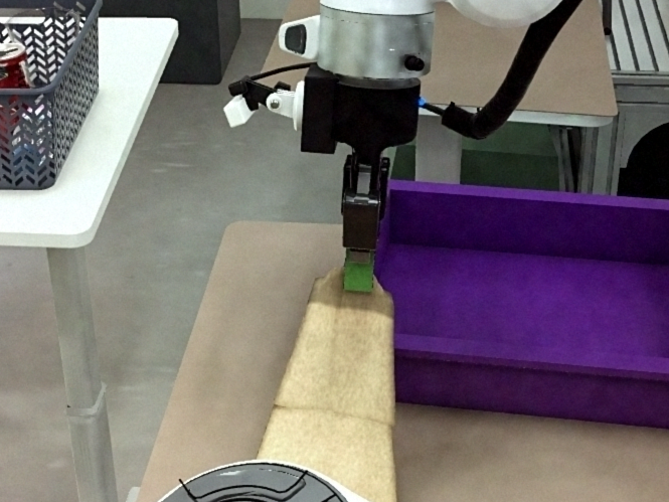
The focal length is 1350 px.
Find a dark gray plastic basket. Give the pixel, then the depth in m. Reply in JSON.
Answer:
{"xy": [85, 49], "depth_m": 1.648}

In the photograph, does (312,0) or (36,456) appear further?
(36,456)

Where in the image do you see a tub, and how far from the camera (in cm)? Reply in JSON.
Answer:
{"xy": [642, 296], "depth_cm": 132.6}

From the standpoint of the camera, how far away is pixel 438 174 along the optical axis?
1.927m

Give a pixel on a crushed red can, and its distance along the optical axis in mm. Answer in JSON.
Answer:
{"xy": [5, 57], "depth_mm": 1626}

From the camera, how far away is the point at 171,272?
9.928ft

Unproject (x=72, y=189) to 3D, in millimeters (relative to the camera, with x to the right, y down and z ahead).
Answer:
(-298, -70, 1540)

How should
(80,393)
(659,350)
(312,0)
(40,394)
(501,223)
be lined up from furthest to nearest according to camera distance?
(40,394)
(312,0)
(80,393)
(501,223)
(659,350)

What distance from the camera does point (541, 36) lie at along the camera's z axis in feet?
3.224

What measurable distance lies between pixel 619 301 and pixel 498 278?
12.2 cm

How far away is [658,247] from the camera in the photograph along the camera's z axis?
1367 mm

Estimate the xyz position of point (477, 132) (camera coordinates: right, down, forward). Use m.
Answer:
(0.117, -0.097, 1.107)

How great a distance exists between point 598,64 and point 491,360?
812 millimetres

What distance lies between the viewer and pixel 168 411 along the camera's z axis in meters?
1.182

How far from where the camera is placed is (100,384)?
1928 millimetres

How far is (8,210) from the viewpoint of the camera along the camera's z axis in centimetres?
149.8

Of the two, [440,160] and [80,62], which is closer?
[80,62]

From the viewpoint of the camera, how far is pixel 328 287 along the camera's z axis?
1105mm

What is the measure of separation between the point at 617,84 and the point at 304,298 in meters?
0.995

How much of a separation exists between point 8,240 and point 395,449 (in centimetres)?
55.3
